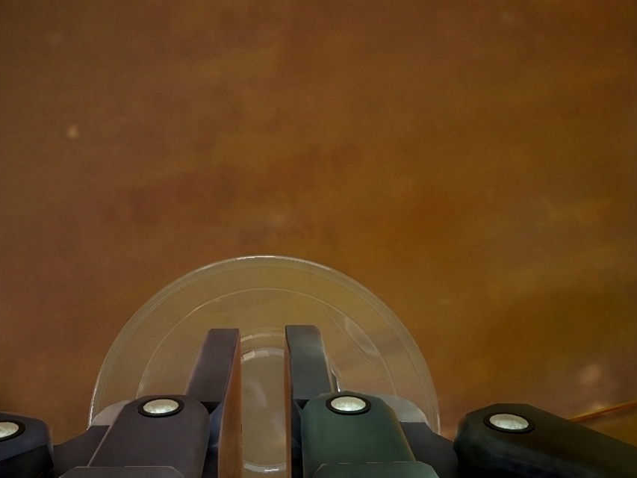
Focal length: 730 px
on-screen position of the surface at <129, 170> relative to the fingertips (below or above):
Above
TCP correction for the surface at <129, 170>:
Left: 1.4 in and up: 1.4 in
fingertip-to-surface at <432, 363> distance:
2.1 in
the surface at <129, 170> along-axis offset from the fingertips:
2.0 in
